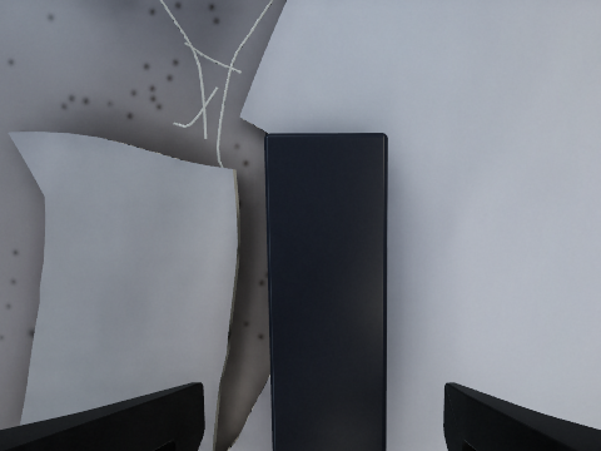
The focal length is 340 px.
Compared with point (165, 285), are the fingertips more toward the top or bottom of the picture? Bottom.
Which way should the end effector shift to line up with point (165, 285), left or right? Left.
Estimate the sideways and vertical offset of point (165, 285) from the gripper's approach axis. 59 millimeters left, 23 millimeters up.
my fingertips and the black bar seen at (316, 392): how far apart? 10 millimeters.
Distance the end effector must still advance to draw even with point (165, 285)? 35 millimeters.
